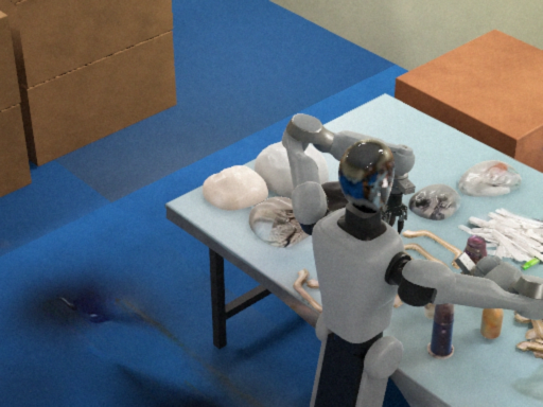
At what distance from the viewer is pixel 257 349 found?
5112 millimetres

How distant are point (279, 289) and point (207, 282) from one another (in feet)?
3.92

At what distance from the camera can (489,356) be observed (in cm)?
400.1

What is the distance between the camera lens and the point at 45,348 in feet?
16.81

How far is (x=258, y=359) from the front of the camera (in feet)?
16.60

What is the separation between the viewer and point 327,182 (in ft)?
15.52

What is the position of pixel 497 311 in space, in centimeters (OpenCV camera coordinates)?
(74.6, 35.5, 400.6)

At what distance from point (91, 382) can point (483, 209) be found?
1.72 m

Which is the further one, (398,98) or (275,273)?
(398,98)

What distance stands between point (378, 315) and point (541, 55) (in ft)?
8.08

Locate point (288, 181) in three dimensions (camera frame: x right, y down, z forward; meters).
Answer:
(0.068, -0.084, 4.696)

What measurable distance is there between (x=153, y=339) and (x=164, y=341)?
5.2 centimetres

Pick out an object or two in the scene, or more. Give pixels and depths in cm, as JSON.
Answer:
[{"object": "blue cylinder", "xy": [443, 340], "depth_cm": 395.3}]

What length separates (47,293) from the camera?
17.759 ft

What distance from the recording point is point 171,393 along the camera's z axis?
4.90m

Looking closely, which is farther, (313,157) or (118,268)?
(118,268)

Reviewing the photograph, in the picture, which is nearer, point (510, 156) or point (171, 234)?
point (510, 156)

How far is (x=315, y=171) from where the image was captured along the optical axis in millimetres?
3830
